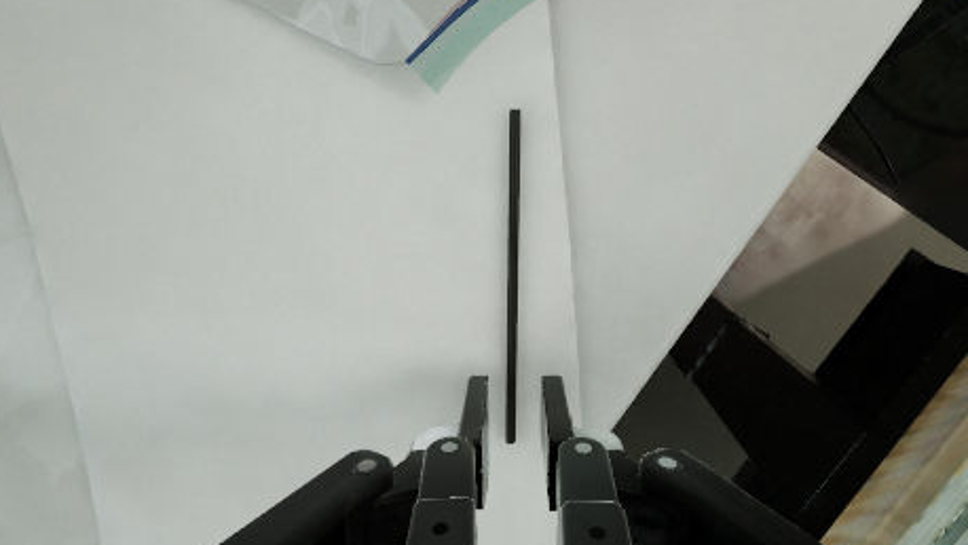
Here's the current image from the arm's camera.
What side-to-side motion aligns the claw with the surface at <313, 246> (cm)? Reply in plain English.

Taken left-right from the claw, the surface at <313, 246> is located 6.9 cm left.

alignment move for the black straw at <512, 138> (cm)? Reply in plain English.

The lateral and vertical move bringing the gripper in line with the black straw is 0.1 cm left and 8.6 cm up.

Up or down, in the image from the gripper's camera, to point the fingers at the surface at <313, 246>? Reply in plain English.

As shown by the wrist cam, the gripper reaches the surface at <313, 246> in aim by moving up.

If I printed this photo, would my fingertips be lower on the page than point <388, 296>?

Yes.

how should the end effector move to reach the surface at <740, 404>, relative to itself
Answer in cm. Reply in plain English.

In the end effector's own frame, reaching the surface at <740, 404> takes a move of 23.6 cm right, 19.1 cm down and 32.2 cm forward.

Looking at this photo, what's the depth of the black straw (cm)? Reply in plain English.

Measured from the camera, the black straw is 16.4 cm away.

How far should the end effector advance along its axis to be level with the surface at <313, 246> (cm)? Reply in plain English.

The along-axis distance from the fingertips to the surface at <313, 246> works out to 1.6 cm.

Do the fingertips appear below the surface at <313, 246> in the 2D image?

Yes.

